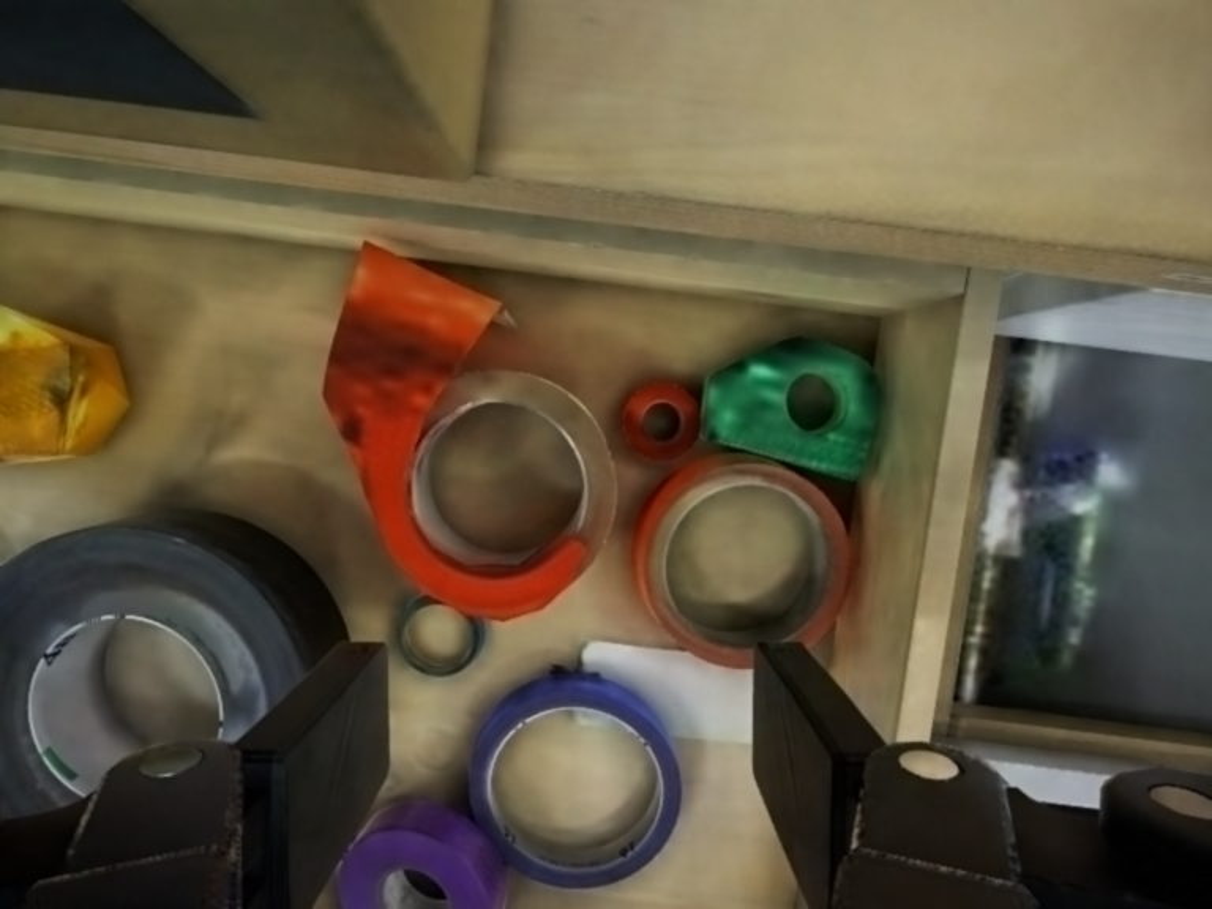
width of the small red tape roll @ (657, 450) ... 3.3 cm
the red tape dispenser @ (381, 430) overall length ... 13.6 cm
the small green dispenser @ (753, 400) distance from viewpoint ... 31.9 cm
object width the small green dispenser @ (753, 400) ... 7.2 cm
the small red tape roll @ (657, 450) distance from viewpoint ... 33.3 cm
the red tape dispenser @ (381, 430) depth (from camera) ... 29.0 cm
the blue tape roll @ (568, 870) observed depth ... 34.3 cm
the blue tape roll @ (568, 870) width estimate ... 9.3 cm
